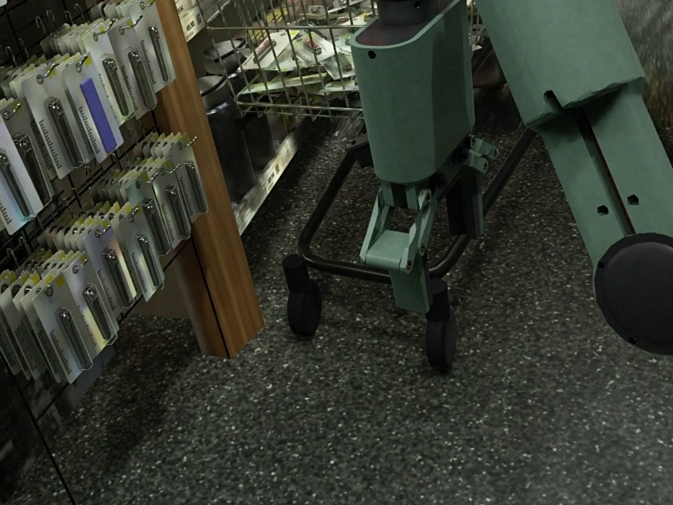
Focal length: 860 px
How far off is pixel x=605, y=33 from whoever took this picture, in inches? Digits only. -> 16.4
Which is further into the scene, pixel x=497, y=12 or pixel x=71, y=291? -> pixel x=71, y=291
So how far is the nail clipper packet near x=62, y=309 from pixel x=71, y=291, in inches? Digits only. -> 1.8
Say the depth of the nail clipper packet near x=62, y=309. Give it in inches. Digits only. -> 36.6
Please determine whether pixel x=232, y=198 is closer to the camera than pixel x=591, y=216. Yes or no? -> No.
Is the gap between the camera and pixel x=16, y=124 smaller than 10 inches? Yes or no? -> No.
